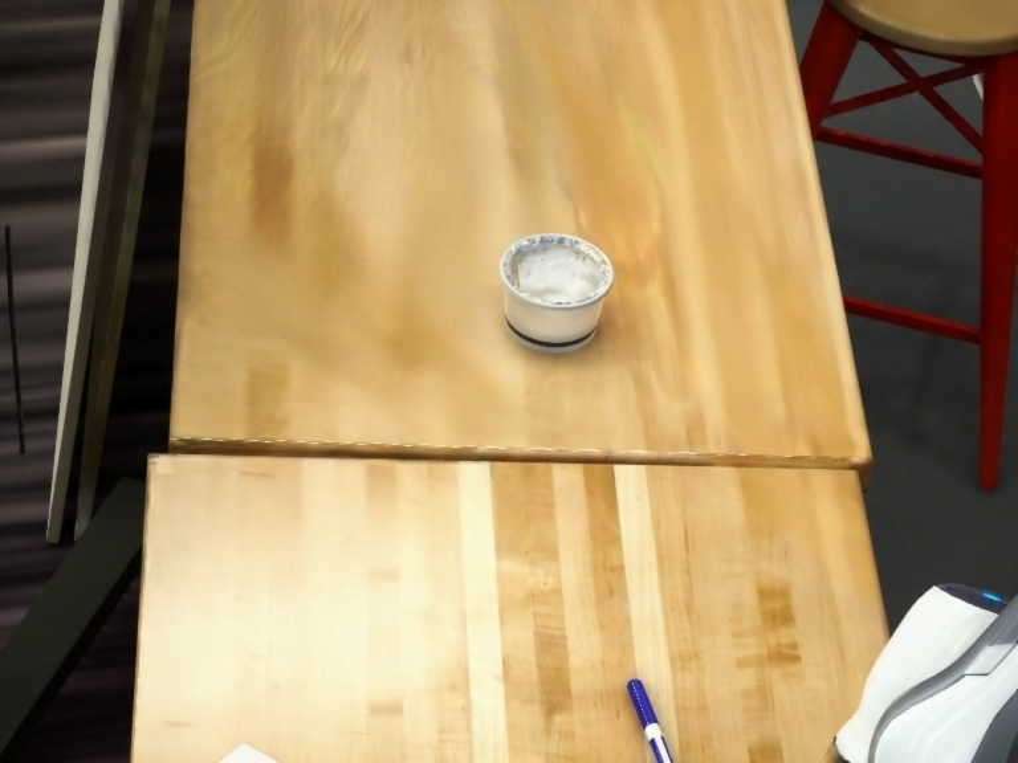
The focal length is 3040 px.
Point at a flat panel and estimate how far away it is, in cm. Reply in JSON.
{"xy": [121, 183], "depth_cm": 369.3}
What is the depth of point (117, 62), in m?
3.260
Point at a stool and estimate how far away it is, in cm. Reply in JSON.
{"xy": [964, 33], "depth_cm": 357.8}
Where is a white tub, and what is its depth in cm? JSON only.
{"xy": [556, 281], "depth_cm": 267.6}
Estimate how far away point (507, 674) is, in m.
2.350
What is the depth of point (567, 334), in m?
2.615
